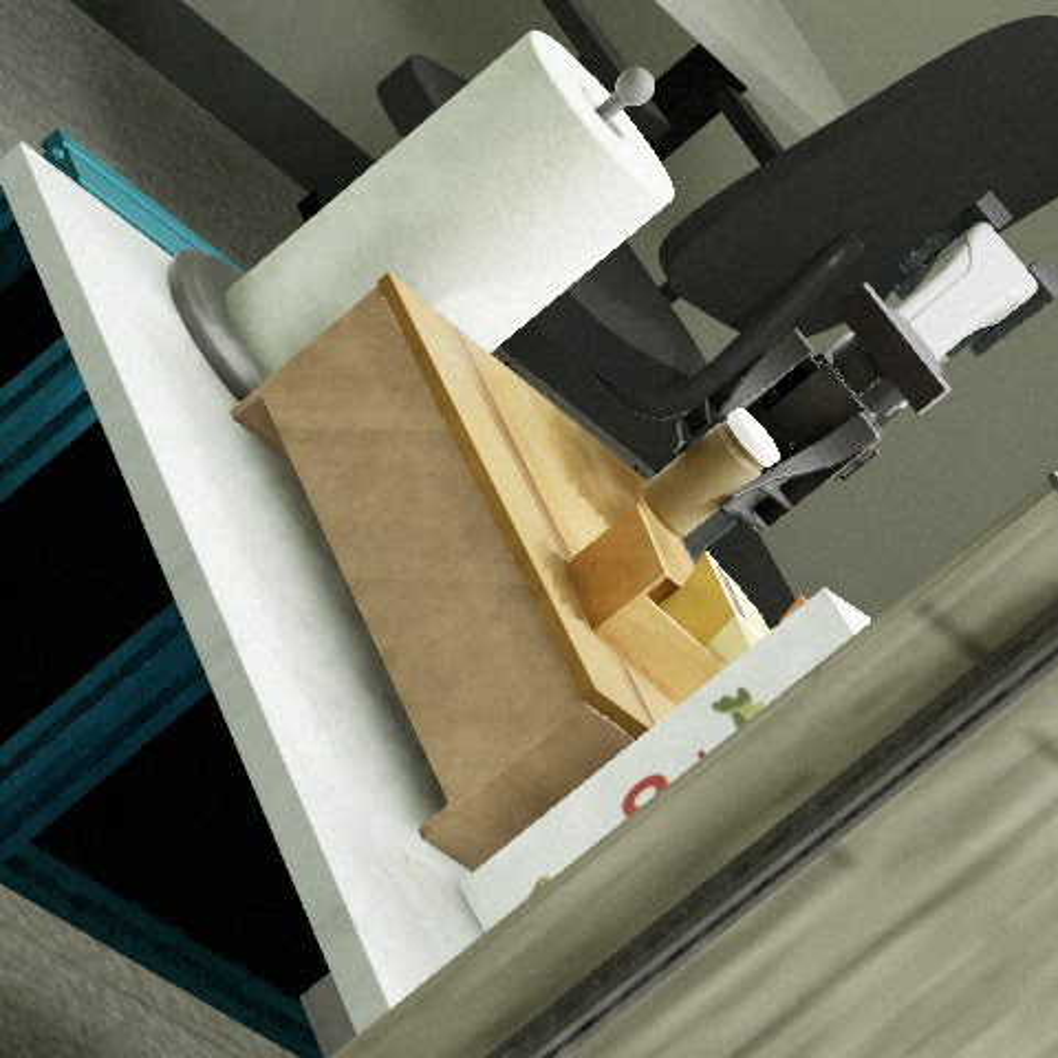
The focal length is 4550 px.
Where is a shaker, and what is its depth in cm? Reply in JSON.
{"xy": [713, 459], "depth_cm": 290.8}
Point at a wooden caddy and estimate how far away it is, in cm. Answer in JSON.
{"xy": [638, 576], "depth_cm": 270.7}
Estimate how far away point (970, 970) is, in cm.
254.9
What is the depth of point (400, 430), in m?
2.82
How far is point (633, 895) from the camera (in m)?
2.40
